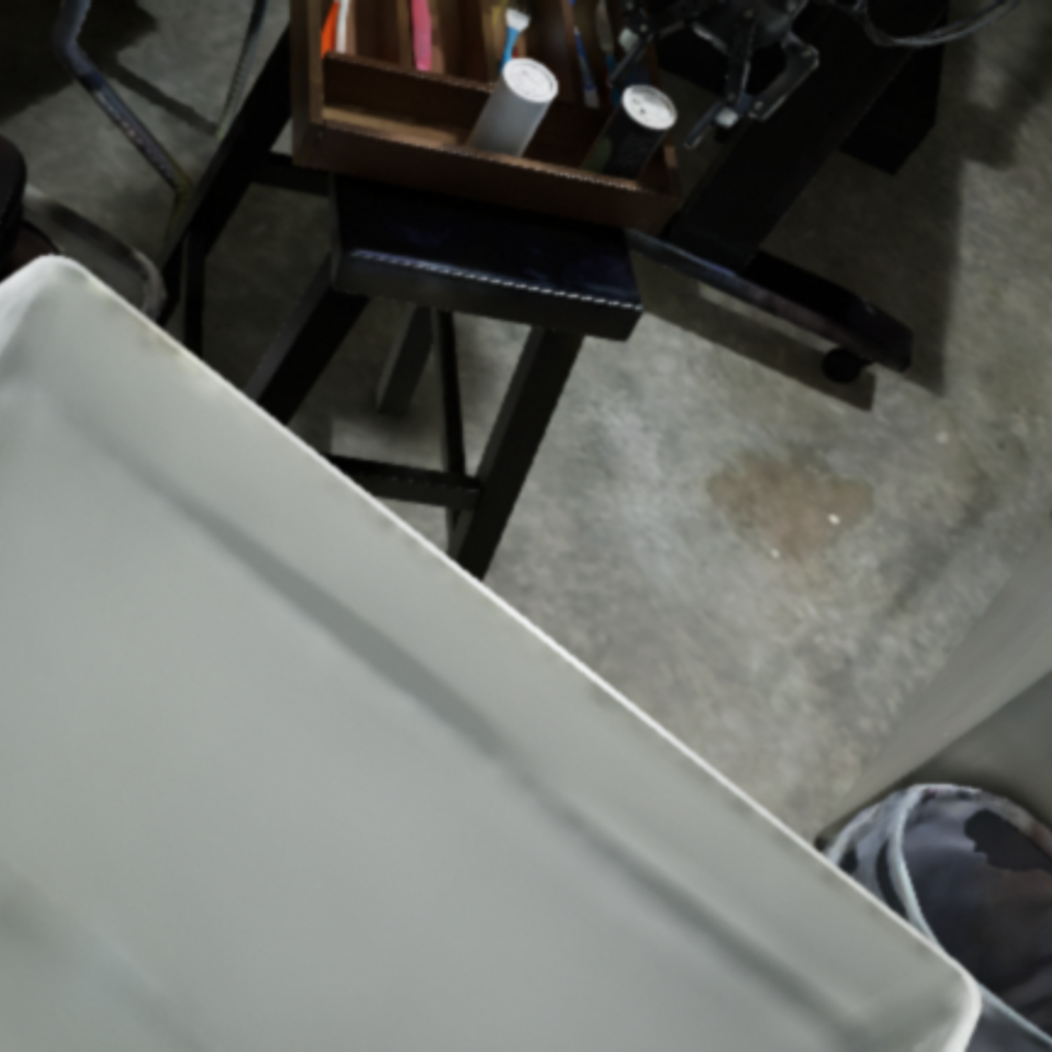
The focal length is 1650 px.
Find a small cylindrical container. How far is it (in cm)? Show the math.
Position in the image: (619, 147)
Edge pixels: (609, 174), (659, 90)
Span in pixels = √((659 - 609)² + (174 - 90)²) = 98 px
Physical span ≈ 7.0 cm
Distance from the camera = focal length × physical span / span in pixels = 1650 × 7.0 / 98 = 117.9 cm
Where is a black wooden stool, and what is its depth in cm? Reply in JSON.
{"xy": [405, 225], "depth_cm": 118.9}
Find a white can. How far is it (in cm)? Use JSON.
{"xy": [517, 96], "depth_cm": 116.4}
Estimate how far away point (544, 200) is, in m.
1.23
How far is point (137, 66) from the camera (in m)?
2.17
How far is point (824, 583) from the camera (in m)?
2.06
